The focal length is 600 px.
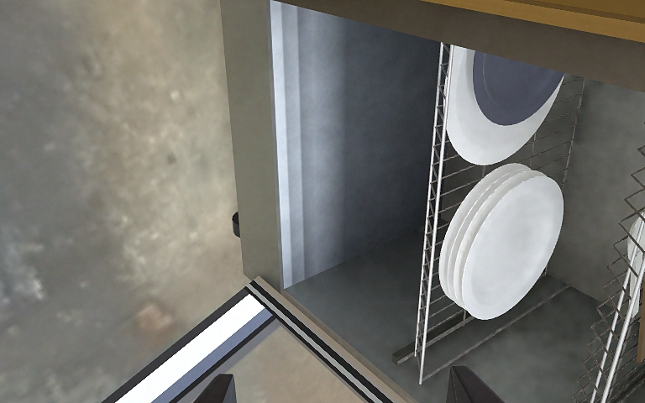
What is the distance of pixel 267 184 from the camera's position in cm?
99.7

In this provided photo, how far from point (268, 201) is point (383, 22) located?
1.410 ft

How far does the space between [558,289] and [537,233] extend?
232 mm

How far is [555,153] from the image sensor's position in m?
1.023

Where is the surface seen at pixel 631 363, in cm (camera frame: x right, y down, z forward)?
(46.7, 24.5, 90.8)

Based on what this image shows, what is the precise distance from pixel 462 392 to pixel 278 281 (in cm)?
98.7

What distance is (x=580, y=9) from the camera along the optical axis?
0.448 m

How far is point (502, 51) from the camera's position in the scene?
55.3 centimetres

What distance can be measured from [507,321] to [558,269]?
173mm

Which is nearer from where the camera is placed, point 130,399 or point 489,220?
point 489,220

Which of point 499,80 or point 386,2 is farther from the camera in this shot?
point 499,80

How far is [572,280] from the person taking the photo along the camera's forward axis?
1.073m

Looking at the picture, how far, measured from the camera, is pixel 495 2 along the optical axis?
506 mm

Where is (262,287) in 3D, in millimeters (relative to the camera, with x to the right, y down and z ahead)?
(-111, 159, 1108)

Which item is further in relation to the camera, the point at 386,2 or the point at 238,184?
the point at 238,184

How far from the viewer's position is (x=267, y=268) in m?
1.094

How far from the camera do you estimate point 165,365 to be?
1037 mm
